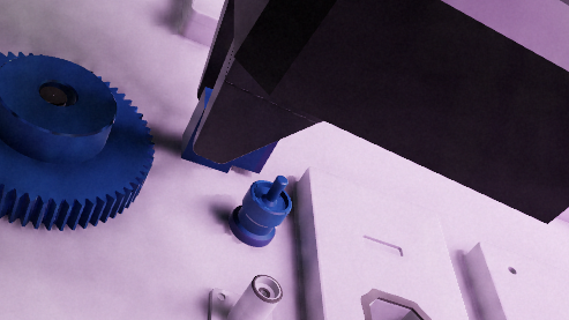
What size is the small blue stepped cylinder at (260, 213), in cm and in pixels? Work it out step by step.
Physical size ≈ 2.3 cm
Endpoints: (240, 241), (286, 178)
Apparent size = sqrt((286 - 240)^2 + (241 - 178)^2) = 78 px
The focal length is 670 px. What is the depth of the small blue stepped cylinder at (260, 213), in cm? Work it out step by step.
Distance from the camera = focal length * physical size / apparent size = 670 * 2.3 / 78 = 19.8 cm
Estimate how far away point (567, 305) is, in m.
0.222
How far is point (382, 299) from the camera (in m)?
0.189
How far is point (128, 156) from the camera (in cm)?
18.8
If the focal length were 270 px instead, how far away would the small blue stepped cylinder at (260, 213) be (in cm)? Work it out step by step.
Distance from the camera = focal length * physical size / apparent size = 270 * 2.3 / 78 = 8.0 cm
